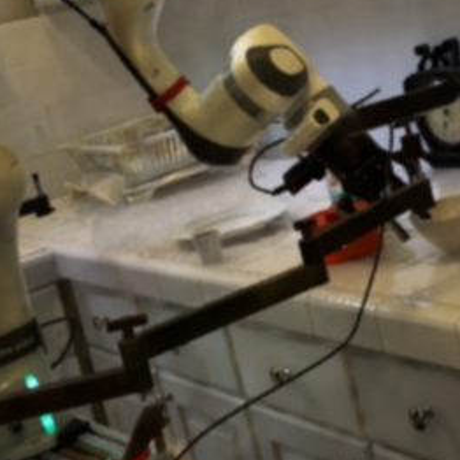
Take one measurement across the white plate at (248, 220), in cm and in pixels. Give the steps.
Real size ≈ 20.3 cm
Opposite edges: (172, 238), (285, 209)
Apparent size = sqrt((285 - 172)^2 + (238 - 209)^2) = 117 px
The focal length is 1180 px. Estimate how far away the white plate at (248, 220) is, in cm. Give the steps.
Depth = focal length * real size / apparent size = 1180 * 20.3 / 117 = 204.7 cm
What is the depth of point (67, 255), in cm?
229.0
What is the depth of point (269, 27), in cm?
164.6
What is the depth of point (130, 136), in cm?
314.6
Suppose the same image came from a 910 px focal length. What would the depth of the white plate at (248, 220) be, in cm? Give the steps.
Depth = focal length * real size / apparent size = 910 * 20.3 / 117 = 157.9 cm
